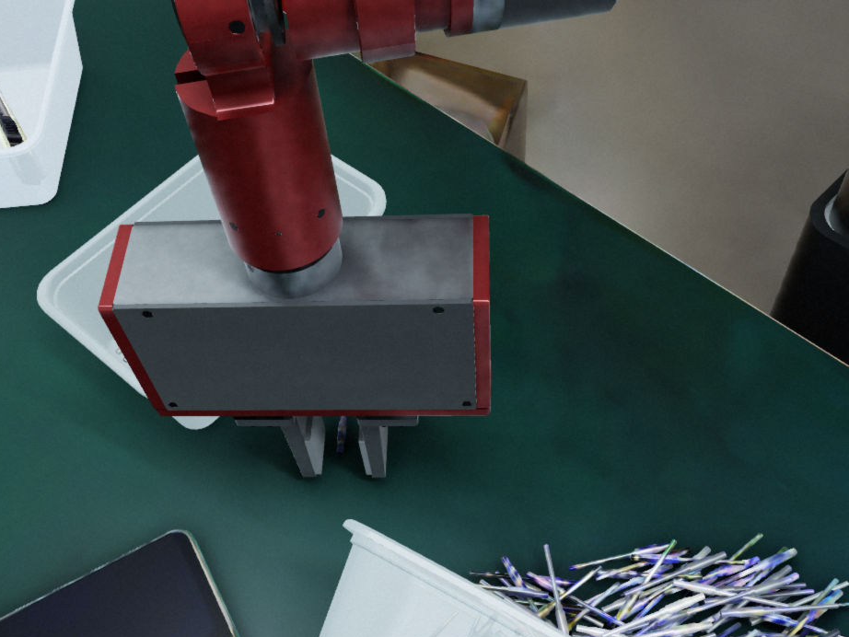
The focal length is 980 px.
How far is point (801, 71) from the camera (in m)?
1.728
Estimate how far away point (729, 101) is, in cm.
170.5
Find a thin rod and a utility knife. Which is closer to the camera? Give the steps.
Thin rod: at (691, 569), depth ~ 45.1 cm
Utility knife: at (3, 113), depth ~ 67.9 cm
Compare the depths: 45.1 < 67.9
Closer to the camera: thin rod
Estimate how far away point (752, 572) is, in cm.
45.3
